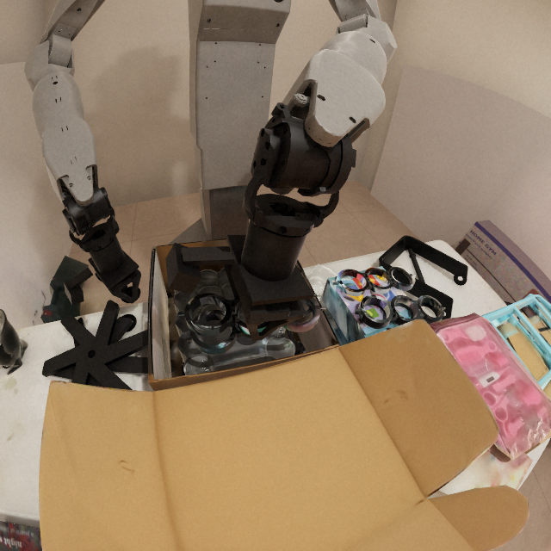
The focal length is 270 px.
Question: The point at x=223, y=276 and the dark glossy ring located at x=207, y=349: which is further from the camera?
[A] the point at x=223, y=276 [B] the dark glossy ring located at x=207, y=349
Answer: [A] the point at x=223, y=276

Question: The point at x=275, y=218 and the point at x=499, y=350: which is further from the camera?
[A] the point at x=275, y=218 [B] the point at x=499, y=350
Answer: [B] the point at x=499, y=350

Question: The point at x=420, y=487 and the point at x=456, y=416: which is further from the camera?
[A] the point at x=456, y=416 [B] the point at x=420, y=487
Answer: [A] the point at x=456, y=416

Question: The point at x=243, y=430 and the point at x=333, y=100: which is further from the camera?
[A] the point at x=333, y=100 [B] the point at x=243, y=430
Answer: [B] the point at x=243, y=430

